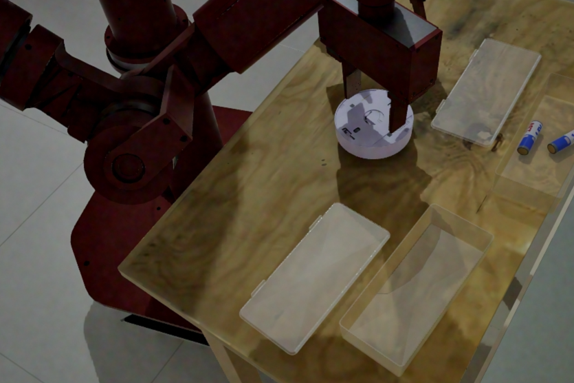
**Question:** Could a parallel gripper set to 6 cm close around the clear plastic box @ (437, 272)? Yes or no?
**Answer:** No.

**Question:** Depth reading at the clear plastic box @ (437, 272)?
**Answer:** 67.7 cm.

**Question:** how far away is the white smoke detector @ (392, 140) from the camera in this shot
**Answer:** 74.3 cm.

